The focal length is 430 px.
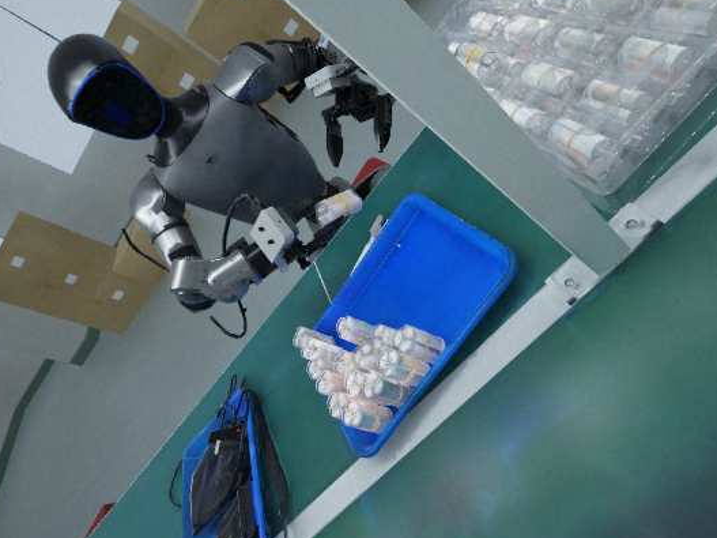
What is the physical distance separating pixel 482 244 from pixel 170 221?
50.2cm

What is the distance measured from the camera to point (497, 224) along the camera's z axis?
596 millimetres

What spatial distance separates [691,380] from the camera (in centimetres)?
39.2

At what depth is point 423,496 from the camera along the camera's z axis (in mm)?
532

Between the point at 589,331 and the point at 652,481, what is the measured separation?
138 millimetres

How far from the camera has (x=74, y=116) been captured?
21.84 inches

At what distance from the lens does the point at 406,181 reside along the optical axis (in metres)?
0.77

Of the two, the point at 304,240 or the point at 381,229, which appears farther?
the point at 304,240

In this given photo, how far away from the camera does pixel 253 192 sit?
2.525 feet

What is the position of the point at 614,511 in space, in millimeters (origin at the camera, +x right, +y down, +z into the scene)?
(221, 210, 398)

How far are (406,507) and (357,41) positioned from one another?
520 millimetres

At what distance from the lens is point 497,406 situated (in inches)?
19.94

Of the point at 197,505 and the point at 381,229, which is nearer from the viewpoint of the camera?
the point at 381,229

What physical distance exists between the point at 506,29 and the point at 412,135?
1.49 metres

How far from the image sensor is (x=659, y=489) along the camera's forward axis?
0.38 m

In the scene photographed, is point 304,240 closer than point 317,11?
No

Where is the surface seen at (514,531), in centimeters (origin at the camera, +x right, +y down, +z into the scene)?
(15.3, 25.9, 44.8)
